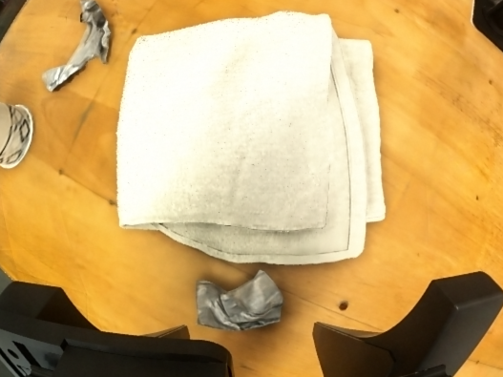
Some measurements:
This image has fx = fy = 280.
Relative to where the gripper currently aims, the white paper cup lies 9.2 inches to the left and 4.6 inches up.
Of the white cloth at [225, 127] and the crumpled foil at [249, 303], the fingers are closer to the crumpled foil.
Along the gripper's pointing direction, the point at [398, 138] lies ahead of the fingertips by 4.4 inches.
